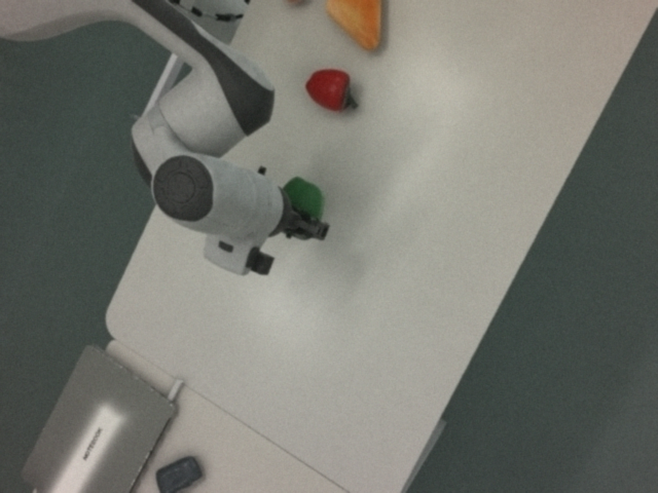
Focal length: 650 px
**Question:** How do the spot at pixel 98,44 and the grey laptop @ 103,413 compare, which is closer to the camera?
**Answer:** the grey laptop @ 103,413

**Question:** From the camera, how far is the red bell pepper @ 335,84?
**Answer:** 1.00 m

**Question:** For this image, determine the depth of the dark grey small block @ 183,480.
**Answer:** 1.08 m

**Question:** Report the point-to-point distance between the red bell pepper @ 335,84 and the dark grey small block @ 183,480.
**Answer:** 0.69 m

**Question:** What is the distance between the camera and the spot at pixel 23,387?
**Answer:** 2.25 m

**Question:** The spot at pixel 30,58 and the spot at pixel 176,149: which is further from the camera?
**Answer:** the spot at pixel 30,58

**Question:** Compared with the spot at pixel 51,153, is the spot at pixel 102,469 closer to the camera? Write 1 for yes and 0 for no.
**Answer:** 1

